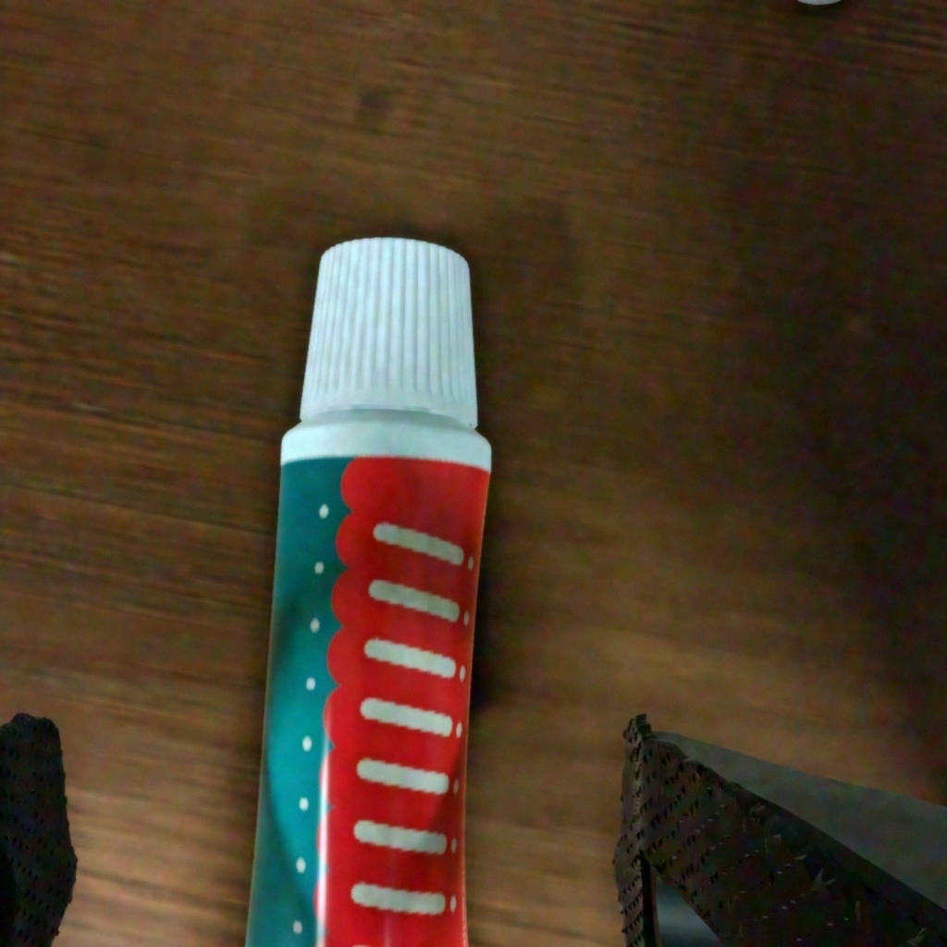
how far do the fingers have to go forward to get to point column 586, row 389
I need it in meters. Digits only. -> 0.030
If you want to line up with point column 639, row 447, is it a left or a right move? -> right
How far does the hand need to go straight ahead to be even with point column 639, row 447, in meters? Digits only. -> 0.028
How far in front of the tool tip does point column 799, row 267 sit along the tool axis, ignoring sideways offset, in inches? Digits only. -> 1.4
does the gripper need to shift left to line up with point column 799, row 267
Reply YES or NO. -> NO
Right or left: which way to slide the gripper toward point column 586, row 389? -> right
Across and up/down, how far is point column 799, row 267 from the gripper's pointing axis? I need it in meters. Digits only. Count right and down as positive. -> (0.048, -0.045)
